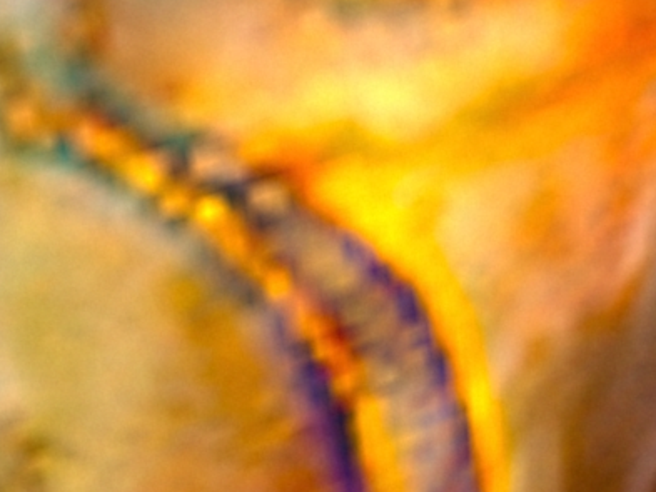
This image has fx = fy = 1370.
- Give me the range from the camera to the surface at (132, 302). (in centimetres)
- around 7.8 centimetres
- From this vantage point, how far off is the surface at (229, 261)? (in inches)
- around 3.1 inches
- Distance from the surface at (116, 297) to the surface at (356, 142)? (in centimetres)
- around 1.6 centimetres
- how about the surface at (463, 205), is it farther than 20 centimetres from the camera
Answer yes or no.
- no
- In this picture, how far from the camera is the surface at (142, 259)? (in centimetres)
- around 7.7 centimetres
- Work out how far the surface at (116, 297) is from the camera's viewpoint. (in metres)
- around 0.077 metres
